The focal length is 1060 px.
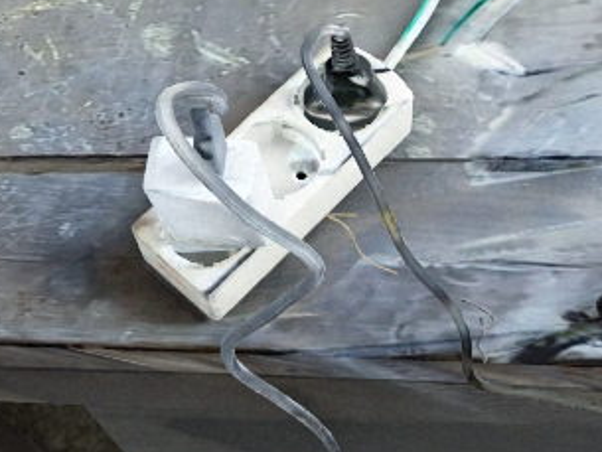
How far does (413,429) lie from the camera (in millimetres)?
576

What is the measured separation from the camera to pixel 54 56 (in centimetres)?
53.2

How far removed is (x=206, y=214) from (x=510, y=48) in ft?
0.61

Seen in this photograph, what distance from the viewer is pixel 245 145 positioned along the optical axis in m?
0.40

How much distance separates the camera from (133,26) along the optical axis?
21.12 inches

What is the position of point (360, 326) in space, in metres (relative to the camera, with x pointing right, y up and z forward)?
(0.025, -0.043, 0.456)

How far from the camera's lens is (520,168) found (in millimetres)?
485

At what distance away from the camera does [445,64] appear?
1.680ft

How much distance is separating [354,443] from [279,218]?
20.5 cm

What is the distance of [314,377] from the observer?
1.578 feet

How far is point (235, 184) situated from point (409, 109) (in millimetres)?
114

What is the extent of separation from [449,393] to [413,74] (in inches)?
5.91

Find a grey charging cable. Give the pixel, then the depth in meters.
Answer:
(314, 263), 0.383 meters

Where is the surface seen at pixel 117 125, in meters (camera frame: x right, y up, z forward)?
(-0.089, 0.049, 0.511)

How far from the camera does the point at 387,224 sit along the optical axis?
0.40 m
